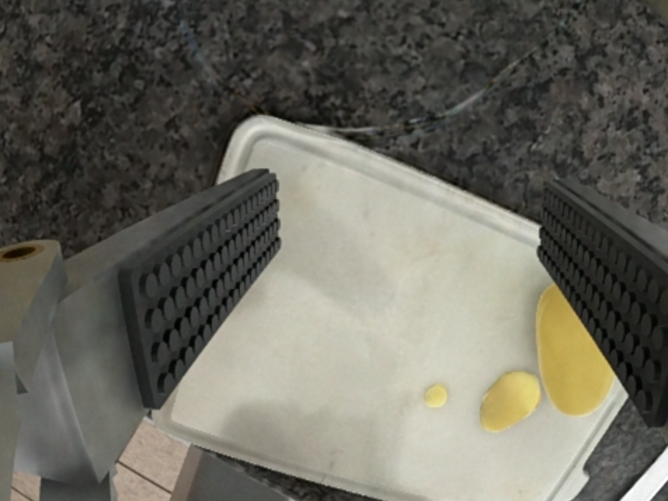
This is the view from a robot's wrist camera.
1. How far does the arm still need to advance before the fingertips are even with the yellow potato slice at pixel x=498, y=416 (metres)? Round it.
0.22 m
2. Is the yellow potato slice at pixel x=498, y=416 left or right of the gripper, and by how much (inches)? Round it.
right 3 in
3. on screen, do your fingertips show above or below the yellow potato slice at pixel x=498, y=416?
above
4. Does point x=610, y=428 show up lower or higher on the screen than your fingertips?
lower
